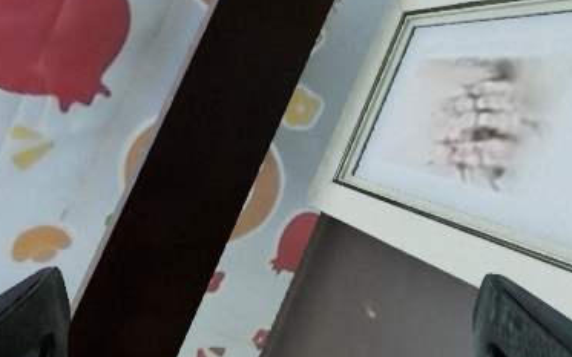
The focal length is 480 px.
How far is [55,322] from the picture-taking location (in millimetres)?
91

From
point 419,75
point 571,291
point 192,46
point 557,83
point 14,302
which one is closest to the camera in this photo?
point 14,302

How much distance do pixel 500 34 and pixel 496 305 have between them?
172 mm

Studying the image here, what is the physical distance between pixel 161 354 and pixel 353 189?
132mm

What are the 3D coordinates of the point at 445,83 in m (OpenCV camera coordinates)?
(0.079, -0.049, 0.242)

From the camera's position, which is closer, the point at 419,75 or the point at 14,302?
the point at 14,302

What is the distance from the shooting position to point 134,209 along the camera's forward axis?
0.23 meters

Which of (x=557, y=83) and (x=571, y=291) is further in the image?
(x=557, y=83)

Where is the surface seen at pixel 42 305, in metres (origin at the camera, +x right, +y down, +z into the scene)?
(-0.044, 0.022, 0.086)

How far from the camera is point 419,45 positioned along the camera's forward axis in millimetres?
267

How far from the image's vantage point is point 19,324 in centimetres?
7.9

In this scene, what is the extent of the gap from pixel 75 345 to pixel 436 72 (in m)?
0.22

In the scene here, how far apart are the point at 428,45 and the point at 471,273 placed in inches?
5.11

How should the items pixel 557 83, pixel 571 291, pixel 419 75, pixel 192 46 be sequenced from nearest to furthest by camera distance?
pixel 571 291 < pixel 557 83 < pixel 192 46 < pixel 419 75

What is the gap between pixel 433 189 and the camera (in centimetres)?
22.6

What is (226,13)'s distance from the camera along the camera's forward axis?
23.5 cm

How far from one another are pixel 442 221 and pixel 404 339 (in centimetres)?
5.9

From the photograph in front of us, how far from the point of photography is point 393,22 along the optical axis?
28.1 centimetres

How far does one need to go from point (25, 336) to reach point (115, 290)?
0.17 meters

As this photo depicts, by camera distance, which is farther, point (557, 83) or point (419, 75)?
point (419, 75)

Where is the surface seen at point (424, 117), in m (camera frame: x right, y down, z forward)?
(0.069, -0.032, 0.246)

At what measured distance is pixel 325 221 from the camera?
0.30 m

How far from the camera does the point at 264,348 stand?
307 mm
